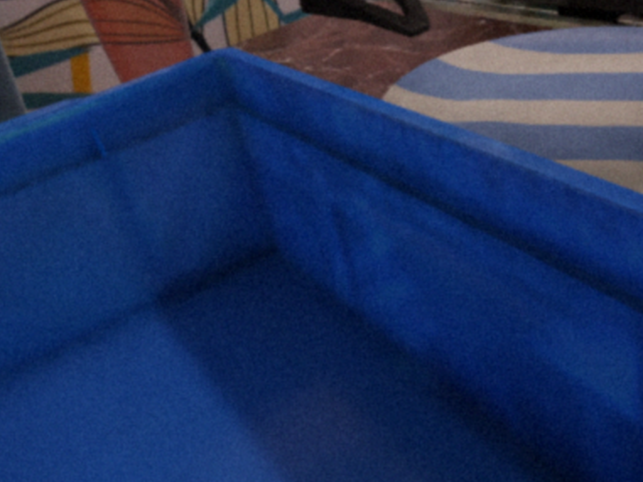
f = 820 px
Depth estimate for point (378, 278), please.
305 millimeters
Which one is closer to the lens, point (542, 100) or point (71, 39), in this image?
Point (542, 100)
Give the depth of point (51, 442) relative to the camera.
318 millimeters
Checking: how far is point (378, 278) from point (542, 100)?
145 millimeters
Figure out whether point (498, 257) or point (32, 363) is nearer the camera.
Point (498, 257)
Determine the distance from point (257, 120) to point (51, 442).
153 millimeters
